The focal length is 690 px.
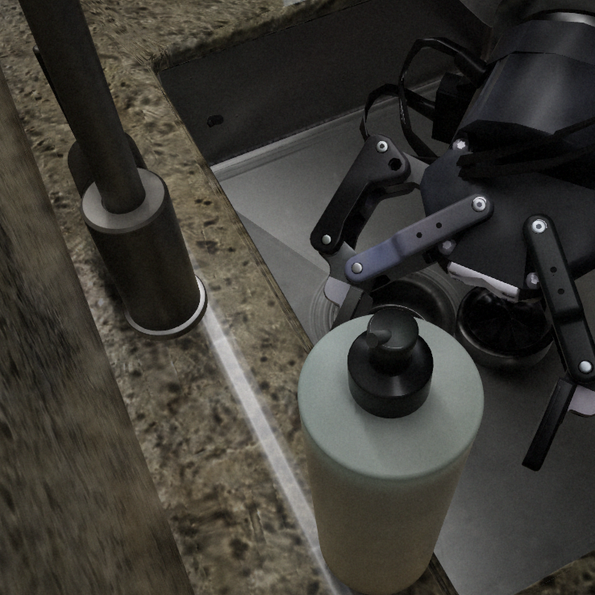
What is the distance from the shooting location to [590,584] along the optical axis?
35.2 centimetres

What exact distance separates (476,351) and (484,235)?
332mm

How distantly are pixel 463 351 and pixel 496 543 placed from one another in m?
0.34

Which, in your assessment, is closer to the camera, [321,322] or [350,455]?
[350,455]

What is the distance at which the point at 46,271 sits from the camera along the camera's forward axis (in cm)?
33.1

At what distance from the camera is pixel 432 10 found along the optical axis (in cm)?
73.2

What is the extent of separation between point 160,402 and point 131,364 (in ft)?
0.12

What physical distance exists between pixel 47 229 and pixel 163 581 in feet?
0.76

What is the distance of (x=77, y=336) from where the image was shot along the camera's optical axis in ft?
1.12

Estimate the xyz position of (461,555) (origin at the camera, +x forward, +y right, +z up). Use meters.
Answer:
(0.515, 0.123, -0.193)

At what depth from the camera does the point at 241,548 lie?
374 millimetres

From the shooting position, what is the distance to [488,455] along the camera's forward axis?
560 millimetres

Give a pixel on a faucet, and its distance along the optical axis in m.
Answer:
(102, 159), 0.343 m

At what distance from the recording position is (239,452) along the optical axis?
1.331ft

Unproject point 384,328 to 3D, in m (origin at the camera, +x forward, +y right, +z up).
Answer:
(0.197, 0.025, -0.009)

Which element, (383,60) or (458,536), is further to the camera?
(383,60)

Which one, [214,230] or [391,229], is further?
[391,229]

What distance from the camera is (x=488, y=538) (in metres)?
0.52
